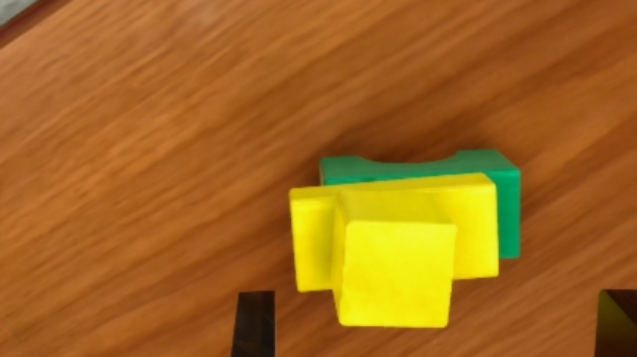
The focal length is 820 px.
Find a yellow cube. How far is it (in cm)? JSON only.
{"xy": [386, 271], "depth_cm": 21.2}
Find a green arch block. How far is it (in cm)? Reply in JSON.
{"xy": [464, 162], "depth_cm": 26.6}
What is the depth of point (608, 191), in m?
0.286
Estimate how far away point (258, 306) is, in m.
0.151
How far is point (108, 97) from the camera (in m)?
0.280
